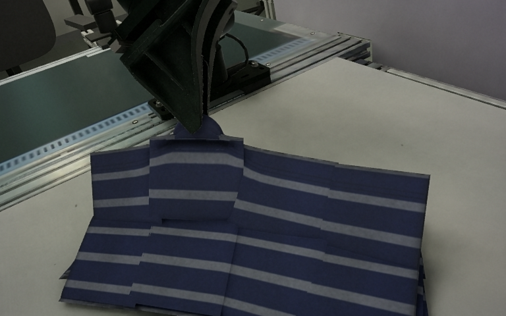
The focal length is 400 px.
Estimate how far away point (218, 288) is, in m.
0.325
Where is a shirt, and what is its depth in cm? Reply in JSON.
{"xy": [248, 218], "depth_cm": 34.9}
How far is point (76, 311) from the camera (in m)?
0.359
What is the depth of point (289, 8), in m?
0.912
